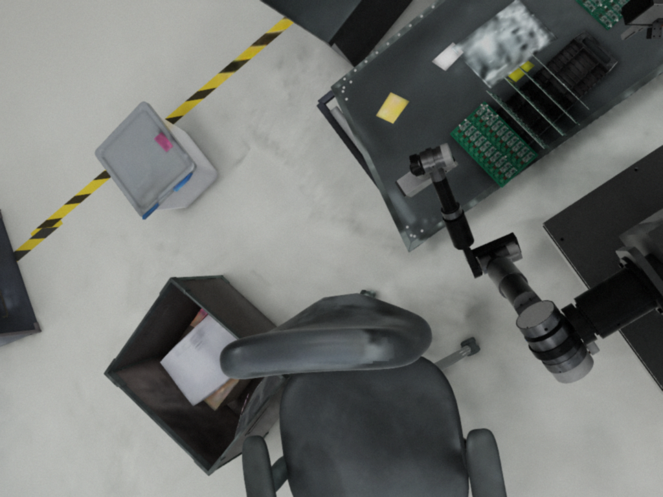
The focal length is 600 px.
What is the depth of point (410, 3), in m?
1.989
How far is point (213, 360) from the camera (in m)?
2.002
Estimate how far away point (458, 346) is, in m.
1.946
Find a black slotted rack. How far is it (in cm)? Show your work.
Pixel: (589, 55)
Edges: (564, 45), (600, 81)
Apparent size = √((600 − 564)² + (81 − 45)²) = 51 px
Real size ≈ 14.2 cm
Depth = focal length × real size ÷ apparent size = 600 × 14.2 ÷ 51 = 167.1 cm
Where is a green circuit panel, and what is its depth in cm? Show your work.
Pixel: (535, 134)
Edges: (491, 92), (547, 148)
Apparent size = √((547 − 491)² + (148 − 92)²) = 79 px
Real size ≈ 21.7 cm
Depth = focal length × real size ÷ apparent size = 600 × 21.7 ÷ 79 = 164.8 cm
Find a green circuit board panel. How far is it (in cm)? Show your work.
Pixel: (491, 149)
Edges: (467, 117), (519, 171)
Apparent size = √((519 − 467)² + (171 − 117)²) = 75 px
Real size ≈ 21.8 cm
Depth = focal length × real size ÷ apparent size = 600 × 21.8 ÷ 75 = 174.4 cm
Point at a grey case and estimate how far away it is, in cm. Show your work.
Pixel: (136, 160)
Edges: (122, 122), (188, 206)
Apparent size = √((188 − 122)² + (206 − 122)²) = 107 px
Real size ≈ 37.0 cm
Depth = focal length × real size ÷ apparent size = 600 × 37.0 ÷ 107 = 207.5 cm
